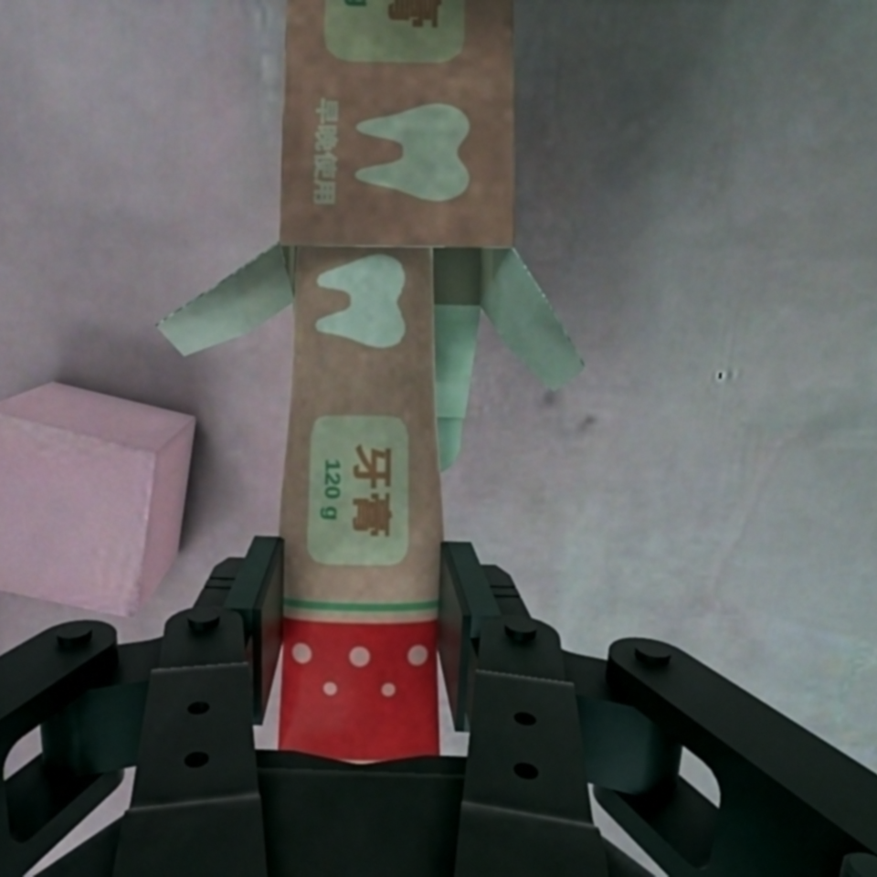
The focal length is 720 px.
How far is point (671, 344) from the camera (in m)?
0.313
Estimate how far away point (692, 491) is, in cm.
33.0
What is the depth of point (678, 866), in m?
0.094
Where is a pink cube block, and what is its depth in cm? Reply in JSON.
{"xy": [104, 472], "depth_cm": 27.2}
